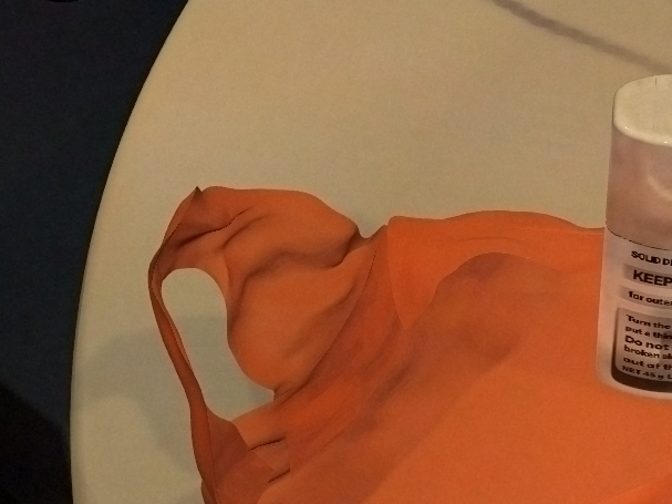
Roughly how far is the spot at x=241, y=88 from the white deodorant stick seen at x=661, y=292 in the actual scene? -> I get 0.203 m.
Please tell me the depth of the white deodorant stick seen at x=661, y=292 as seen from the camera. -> 0.906 m, roughly.
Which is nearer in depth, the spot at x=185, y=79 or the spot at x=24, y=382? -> I'd say the spot at x=185, y=79.
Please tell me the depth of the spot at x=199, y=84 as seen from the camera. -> It's 1.047 m away.
